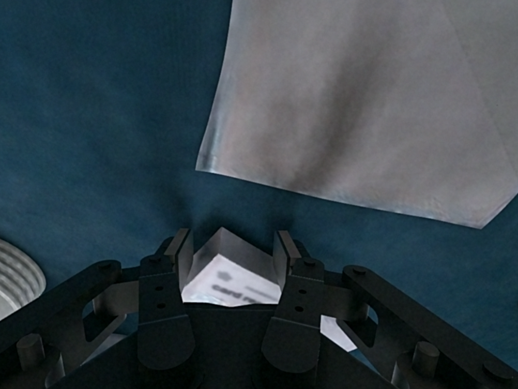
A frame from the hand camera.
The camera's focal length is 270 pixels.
How far from the tips of my gripper is the point at (169, 219) in mm?
41 mm.

Of the point at (248, 239) and the point at (502, 250), which do my fingertips lie closer to?
The point at (248, 239).

